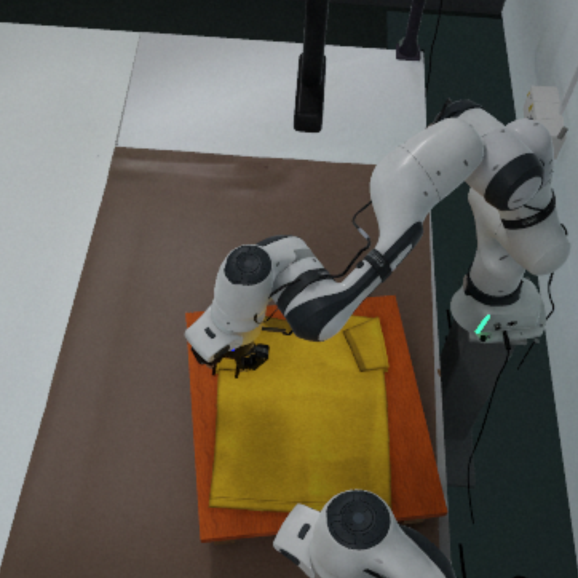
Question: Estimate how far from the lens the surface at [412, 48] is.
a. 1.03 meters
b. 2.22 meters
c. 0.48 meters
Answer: b

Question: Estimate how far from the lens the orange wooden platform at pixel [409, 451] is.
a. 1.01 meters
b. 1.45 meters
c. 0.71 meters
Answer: b

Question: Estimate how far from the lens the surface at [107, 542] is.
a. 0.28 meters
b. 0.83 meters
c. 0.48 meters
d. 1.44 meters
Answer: d

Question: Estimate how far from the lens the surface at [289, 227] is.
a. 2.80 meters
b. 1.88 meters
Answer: b

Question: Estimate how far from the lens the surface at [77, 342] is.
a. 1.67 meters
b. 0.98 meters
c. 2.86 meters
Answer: a

